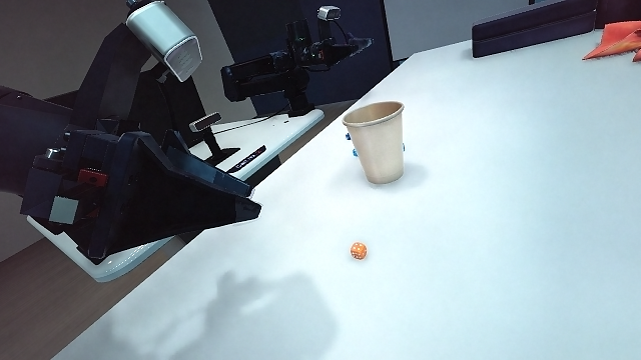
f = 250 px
Kindly provide the distance between the brown paper cup at <384, 149> and the dark case at <521, 22>.
Options: 0.452 m | 0.703 m
=> 0.703 m
I want to know how far the dark case at <521, 22> is from the camera.
Options: 0.413 m | 0.681 m | 1.853 m | 1.123 m
=> 0.681 m
Which is the more faraway one, the brown paper cup at <384, 149> or pixel <540, 282>?
Options: the brown paper cup at <384, 149> | pixel <540, 282>
=> the brown paper cup at <384, 149>
I'd like the distance from the camera to pixel <172, 52>.
Options: 0.134 m | 0.215 m
=> 0.134 m
Depth order question: does pixel <554, 223> come after the orange cloth at <616, 40> going away from the camera?
Options: No | Yes
=> No
Distance of pixel <553, 114> from the lens?
Options: 0.196 m | 0.365 m
=> 0.365 m
Give an estimate of the distance between pixel <554, 223> and the orange cloth at <616, 40>.
Options: 0.589 m | 0.368 m
=> 0.589 m
Checking: how far is pixel <70, 354> from my camera right now?
Options: 0.153 m | 0.090 m | 0.434 m | 0.257 m
=> 0.257 m
